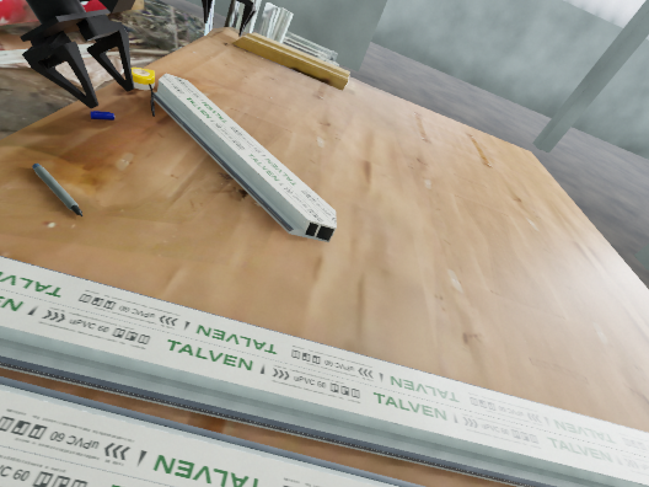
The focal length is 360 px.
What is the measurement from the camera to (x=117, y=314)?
38.4cm

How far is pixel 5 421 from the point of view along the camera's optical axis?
0.925 feet

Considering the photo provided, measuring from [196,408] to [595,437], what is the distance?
0.526 metres

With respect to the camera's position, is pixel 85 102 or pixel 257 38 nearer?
pixel 85 102

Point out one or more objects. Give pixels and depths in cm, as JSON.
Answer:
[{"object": "short white profile", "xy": [296, 202], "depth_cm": 67.1}, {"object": "long white profile", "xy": [551, 442], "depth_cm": 47.9}, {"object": "yellowish-brown block", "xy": [258, 42], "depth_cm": 137.5}, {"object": "grey pen", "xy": [37, 166], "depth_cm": 53.1}]

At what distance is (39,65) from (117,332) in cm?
34.8

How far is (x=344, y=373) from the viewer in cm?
43.8

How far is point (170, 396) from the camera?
0.368 meters

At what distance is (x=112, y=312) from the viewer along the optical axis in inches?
15.07

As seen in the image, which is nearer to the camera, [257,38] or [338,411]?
[338,411]

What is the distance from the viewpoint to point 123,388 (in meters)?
0.357

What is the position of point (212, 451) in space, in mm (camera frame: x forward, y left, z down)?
(324, 102, 188)

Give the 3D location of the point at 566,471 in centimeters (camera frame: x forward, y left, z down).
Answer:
(47.3, -30.0, 28.5)

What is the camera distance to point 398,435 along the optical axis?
1.414ft

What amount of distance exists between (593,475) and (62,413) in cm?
60.1

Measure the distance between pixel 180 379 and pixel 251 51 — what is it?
1.348m

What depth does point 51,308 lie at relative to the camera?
36.1cm

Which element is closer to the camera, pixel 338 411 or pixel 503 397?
pixel 338 411
